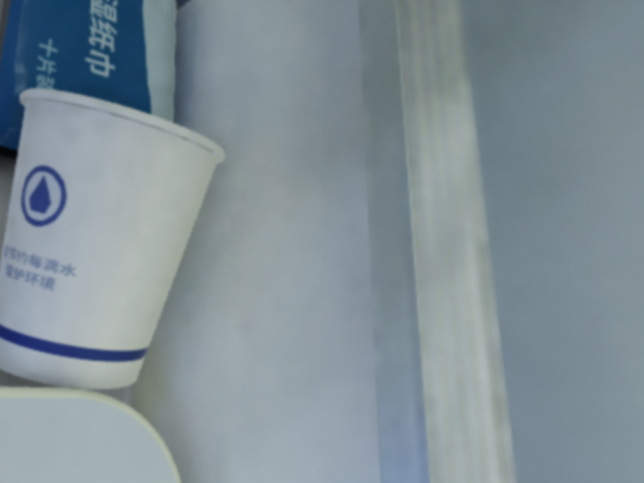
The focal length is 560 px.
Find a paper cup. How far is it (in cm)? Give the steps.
Pixel: (67, 242)
Edges: (57, 386), (126, 107)
Span in pixels = √((126 − 57)² + (386 − 107)²) = 287 px
Real span ≈ 8.9 cm
Depth = focal length × real span / span in pixels = 560 × 8.9 / 287 = 17.4 cm
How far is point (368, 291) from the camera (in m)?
0.180
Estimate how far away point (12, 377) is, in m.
0.218
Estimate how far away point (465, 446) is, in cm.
15.2
